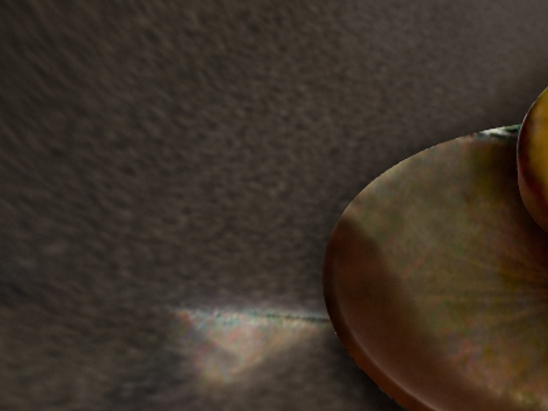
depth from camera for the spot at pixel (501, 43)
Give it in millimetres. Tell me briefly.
342 millimetres from the camera.
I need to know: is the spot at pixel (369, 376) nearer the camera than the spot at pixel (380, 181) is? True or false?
True.
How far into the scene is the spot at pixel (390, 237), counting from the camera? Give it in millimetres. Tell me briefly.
281 millimetres.
